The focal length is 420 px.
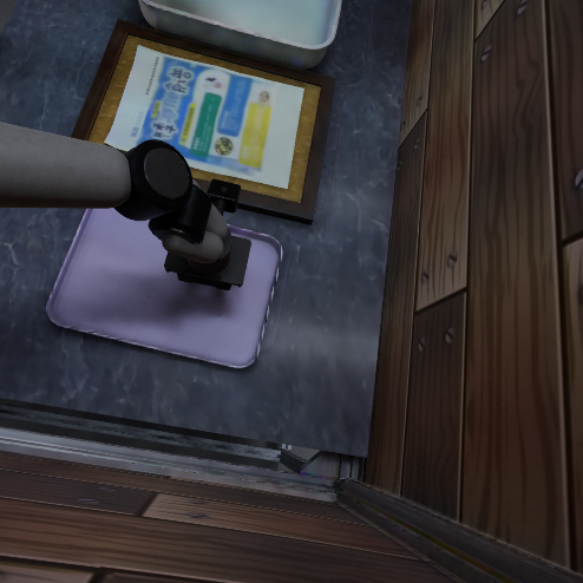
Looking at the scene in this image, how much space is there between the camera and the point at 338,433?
620 mm

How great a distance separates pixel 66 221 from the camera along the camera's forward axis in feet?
2.081

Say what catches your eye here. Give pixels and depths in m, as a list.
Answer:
- cork board [315,84]: 0.771 m

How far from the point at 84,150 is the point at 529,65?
0.435m

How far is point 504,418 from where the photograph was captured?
359 mm

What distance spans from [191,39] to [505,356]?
2.397 ft

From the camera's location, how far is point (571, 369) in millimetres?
302

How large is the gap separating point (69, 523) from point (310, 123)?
67.7 cm

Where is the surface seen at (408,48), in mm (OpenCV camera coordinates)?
(242, -500, 862)

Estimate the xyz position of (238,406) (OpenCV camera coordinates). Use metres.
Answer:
(-0.076, 0.166, 0.605)

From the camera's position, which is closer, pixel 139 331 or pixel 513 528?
pixel 513 528

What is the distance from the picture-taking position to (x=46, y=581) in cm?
19.6

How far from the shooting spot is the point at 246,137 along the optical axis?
71.3 cm

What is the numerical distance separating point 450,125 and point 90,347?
1.952 feet

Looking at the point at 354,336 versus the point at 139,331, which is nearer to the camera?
the point at 139,331

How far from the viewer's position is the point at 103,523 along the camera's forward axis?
0.304m

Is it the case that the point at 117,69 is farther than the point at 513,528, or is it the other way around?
the point at 117,69

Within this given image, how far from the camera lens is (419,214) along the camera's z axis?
629mm
